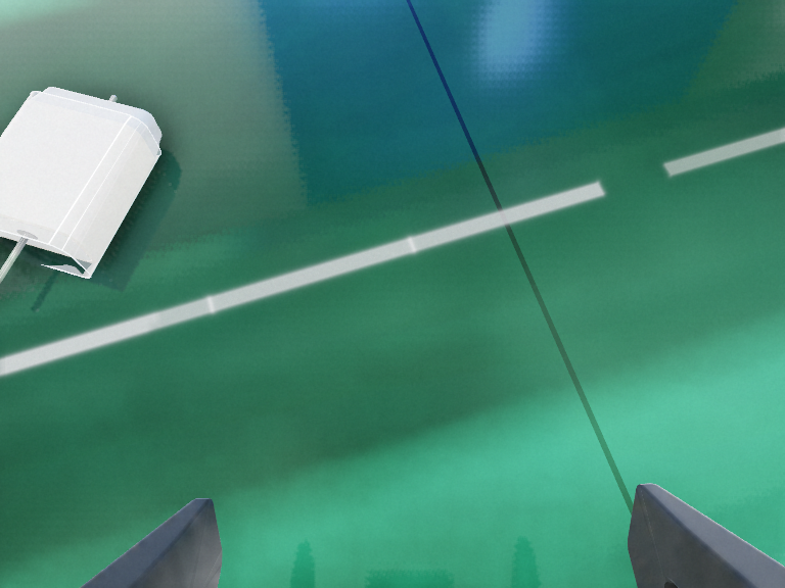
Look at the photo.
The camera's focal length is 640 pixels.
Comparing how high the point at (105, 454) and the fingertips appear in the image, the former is higher.
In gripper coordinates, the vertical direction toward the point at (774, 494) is down.
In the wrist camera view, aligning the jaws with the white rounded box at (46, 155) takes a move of 10.7 cm to the left and 3.9 cm up.
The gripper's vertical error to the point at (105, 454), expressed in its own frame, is 2.9 cm down.
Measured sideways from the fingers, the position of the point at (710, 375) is 8.1 cm to the right.
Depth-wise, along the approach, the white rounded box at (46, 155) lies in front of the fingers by 10.2 cm.
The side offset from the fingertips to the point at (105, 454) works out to 8.2 cm to the left.
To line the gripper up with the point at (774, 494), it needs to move 9.1 cm to the right.
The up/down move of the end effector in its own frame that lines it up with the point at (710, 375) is 1.3 cm down.
